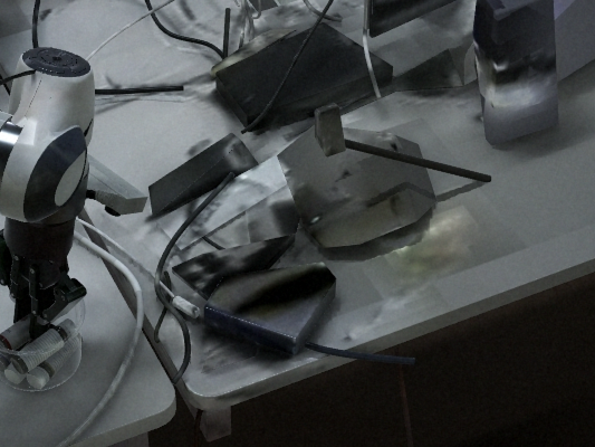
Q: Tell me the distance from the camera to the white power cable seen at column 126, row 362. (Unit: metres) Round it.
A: 2.0
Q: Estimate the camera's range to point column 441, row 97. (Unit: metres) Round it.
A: 2.3
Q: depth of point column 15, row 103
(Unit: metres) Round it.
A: 1.8
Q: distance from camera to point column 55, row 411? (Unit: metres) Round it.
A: 2.0
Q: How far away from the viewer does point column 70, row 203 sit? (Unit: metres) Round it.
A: 1.9
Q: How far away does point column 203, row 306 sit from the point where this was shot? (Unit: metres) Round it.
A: 2.1
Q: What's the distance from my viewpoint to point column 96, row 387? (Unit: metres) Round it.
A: 2.0
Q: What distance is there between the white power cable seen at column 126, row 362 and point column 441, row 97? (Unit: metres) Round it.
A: 0.6
